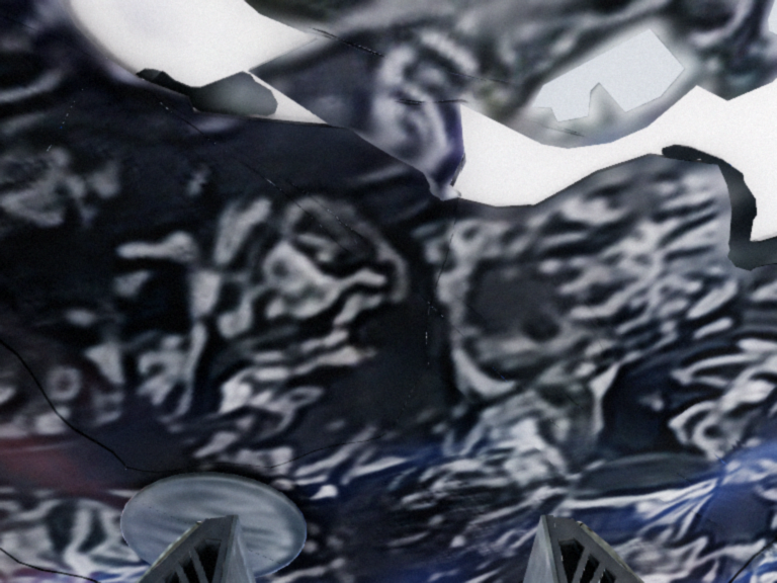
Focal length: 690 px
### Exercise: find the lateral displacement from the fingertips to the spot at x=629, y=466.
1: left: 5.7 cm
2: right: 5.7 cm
2

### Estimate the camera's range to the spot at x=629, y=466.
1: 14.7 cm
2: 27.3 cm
1

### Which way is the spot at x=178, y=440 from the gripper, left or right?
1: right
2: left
2

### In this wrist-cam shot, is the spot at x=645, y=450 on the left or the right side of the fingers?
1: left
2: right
2

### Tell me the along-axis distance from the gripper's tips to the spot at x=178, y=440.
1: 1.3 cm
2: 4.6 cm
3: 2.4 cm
3

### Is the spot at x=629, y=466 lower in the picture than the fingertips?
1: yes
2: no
2

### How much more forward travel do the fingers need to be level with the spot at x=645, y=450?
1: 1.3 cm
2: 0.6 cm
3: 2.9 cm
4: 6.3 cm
3

